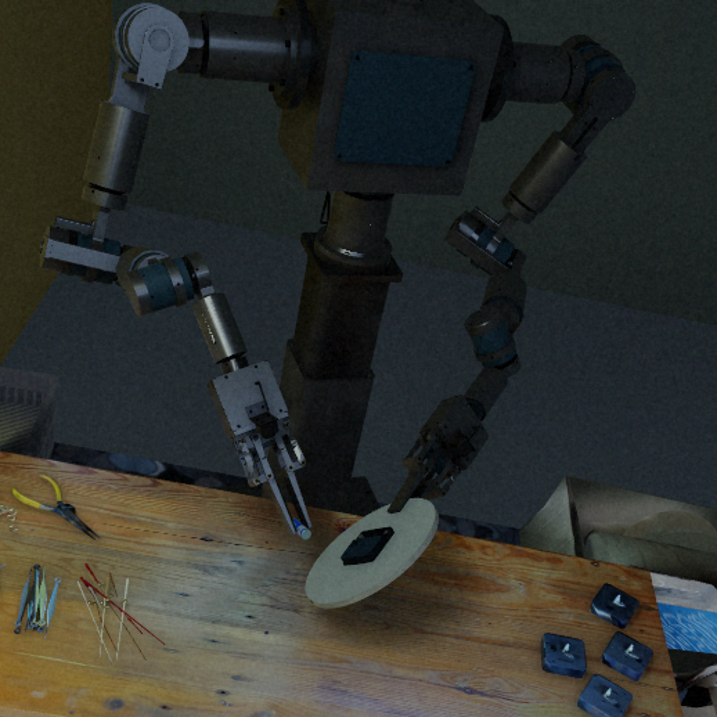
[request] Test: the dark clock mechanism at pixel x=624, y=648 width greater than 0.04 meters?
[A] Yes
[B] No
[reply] [A] Yes
